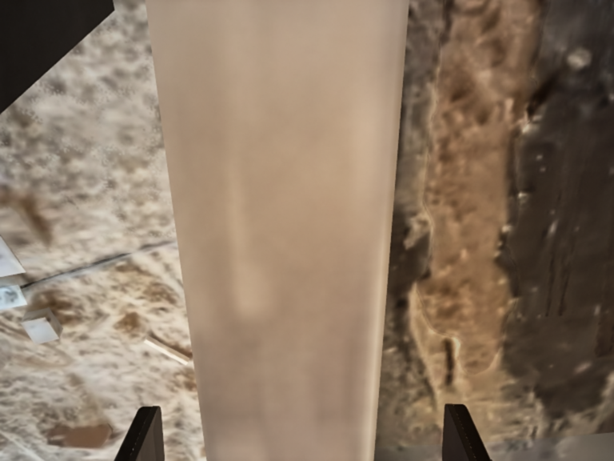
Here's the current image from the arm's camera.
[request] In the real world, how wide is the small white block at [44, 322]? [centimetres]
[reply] 6 centimetres
